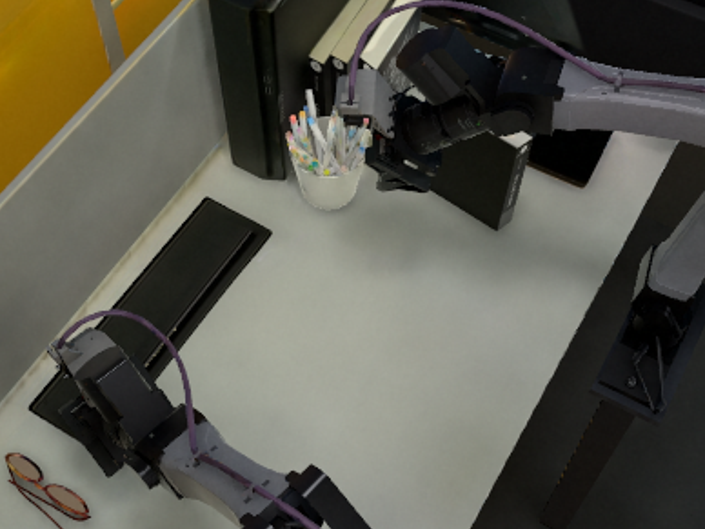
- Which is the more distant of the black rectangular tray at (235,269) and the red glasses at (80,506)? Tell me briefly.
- The black rectangular tray is more distant.
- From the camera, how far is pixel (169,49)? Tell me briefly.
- It's 1.27 meters away.
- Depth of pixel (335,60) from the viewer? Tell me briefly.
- Looks like 1.38 meters.
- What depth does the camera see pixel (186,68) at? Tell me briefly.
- I'd estimate 1.33 meters.
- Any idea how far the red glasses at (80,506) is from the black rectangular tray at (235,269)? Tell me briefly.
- Around 0.39 meters, point to point.
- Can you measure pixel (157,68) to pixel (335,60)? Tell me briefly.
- Roughly 0.25 meters in a straight line.
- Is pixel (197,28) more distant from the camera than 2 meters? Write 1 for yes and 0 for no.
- 0
